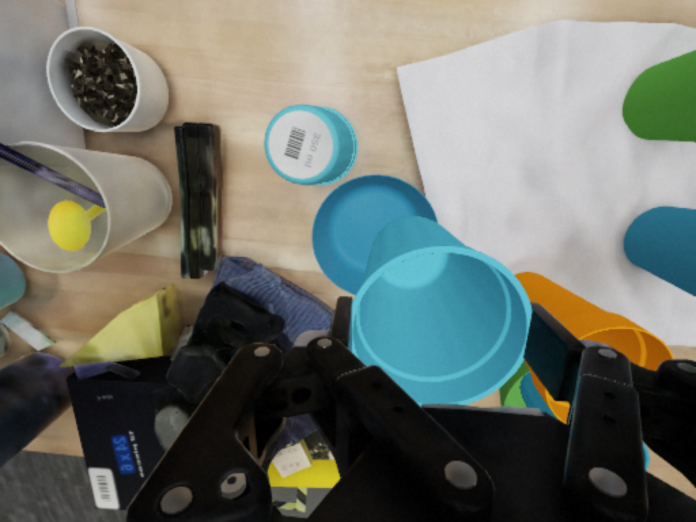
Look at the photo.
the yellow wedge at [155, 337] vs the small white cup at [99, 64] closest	The small white cup.
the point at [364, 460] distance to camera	3.0 inches.
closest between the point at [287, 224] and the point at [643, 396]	The point at [643, 396].
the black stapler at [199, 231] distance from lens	14.7 inches.
